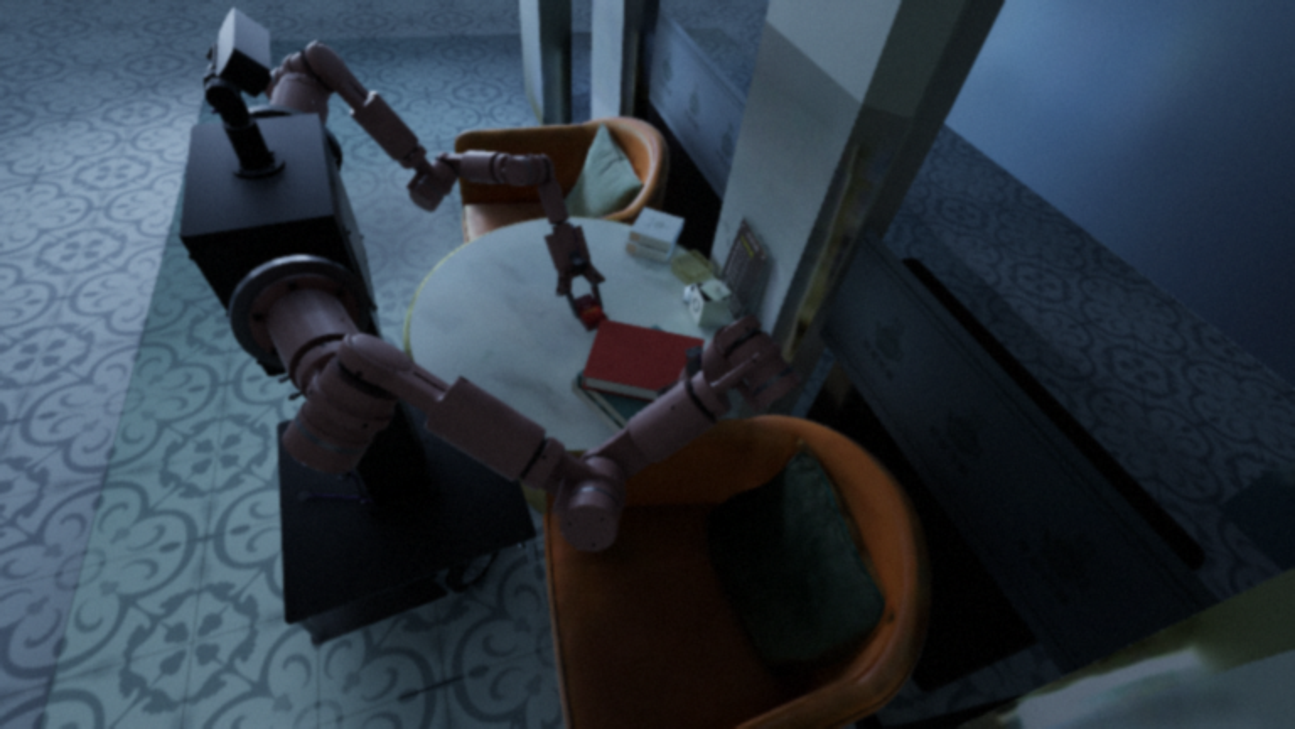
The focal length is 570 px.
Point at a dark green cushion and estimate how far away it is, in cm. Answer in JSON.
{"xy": [795, 598], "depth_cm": 116.5}
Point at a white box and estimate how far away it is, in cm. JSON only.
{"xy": [663, 238], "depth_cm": 152.2}
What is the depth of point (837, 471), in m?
1.177
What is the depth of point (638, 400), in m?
1.092
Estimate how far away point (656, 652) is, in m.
1.202
